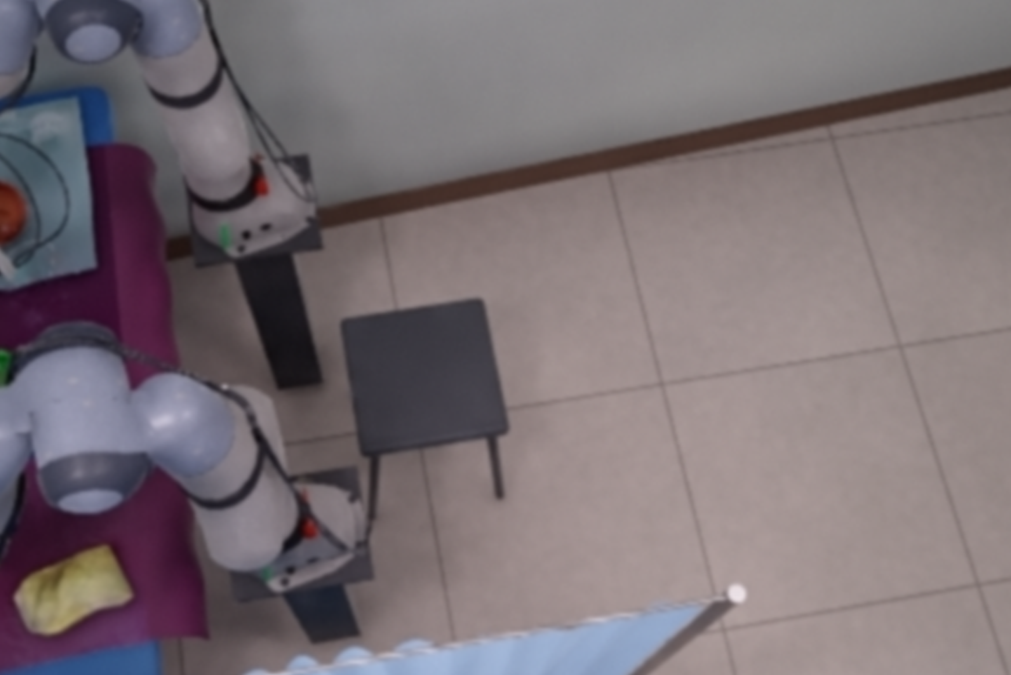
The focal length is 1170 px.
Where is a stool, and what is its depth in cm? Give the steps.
Location: (396, 391)
Edges: (355, 418), (502, 396)
Span in pixels = sqrt((502 - 355)^2 + (418 - 396)^2) = 149 px
Physical span ≈ 29.4 cm
Depth = focal length * physical span / span in pixels = 1170 * 29.4 / 149 = 230.9 cm
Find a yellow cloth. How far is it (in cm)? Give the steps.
Location: (102, 584)
Edges: (21, 614), (119, 570)
Span in pixels = sqrt((119 - 21)^2 + (614 - 570)^2) = 107 px
Physical span ≈ 16.3 cm
Depth = focal length * physical span / span in pixels = 1170 * 16.3 / 107 = 178.2 cm
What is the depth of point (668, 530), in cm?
270.3
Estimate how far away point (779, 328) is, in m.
2.88
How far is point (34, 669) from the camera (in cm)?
184.2
